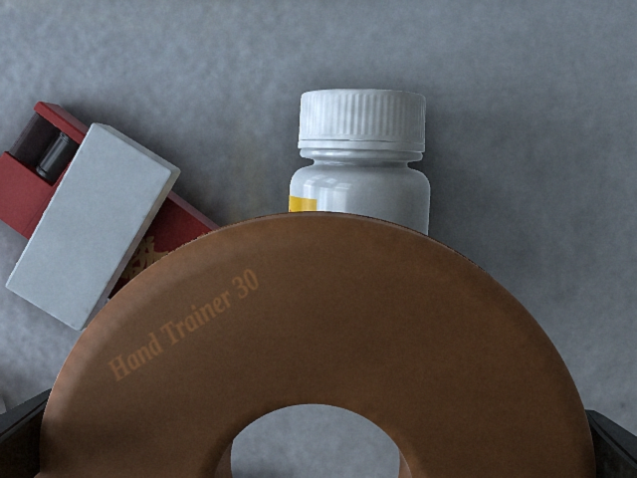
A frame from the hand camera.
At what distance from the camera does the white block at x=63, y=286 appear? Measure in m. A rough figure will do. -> 0.15 meters.
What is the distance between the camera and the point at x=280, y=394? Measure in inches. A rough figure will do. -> 3 inches.
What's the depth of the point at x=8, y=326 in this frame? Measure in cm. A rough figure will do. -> 17 centimeters.
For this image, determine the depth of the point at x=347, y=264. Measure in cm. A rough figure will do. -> 8 centimeters.
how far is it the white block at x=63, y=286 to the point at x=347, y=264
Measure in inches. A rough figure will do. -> 4 inches.
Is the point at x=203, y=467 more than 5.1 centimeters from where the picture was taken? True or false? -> True.
